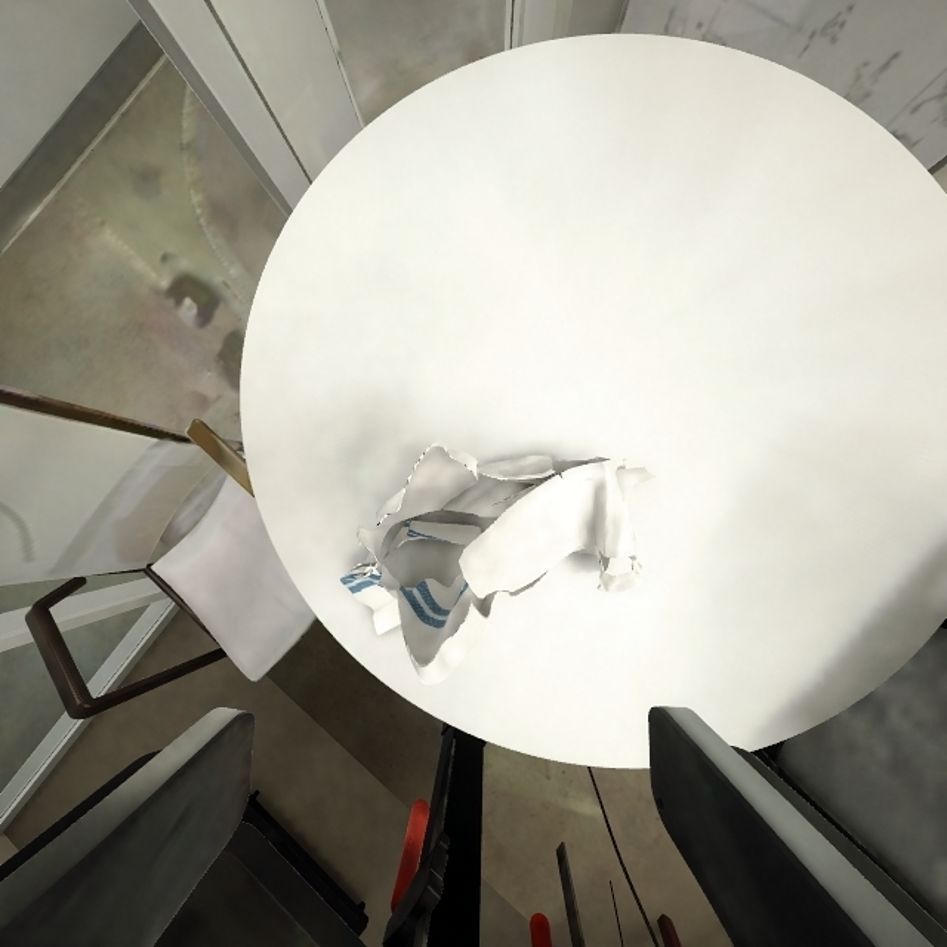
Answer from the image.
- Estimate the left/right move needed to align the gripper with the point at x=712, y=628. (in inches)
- It's 10.5 in right.
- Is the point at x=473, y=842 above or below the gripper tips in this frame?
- The point at x=473, y=842 appears below the gripper tips in the frame.
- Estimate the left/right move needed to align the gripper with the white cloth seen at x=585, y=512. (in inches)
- It's 4.0 in right.
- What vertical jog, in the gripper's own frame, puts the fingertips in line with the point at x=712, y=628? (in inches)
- Move the gripper 3.7 in down.
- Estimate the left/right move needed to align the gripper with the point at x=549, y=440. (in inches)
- It's 3.7 in right.
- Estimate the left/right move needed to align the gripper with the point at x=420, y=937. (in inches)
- It's 1.6 in left.
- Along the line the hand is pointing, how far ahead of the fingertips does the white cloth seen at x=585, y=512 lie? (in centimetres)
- 17.1 cm along the approach axis.
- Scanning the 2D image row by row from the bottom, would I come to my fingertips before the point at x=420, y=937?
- No.
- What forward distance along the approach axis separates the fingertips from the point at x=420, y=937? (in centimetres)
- Still 19.1 cm.
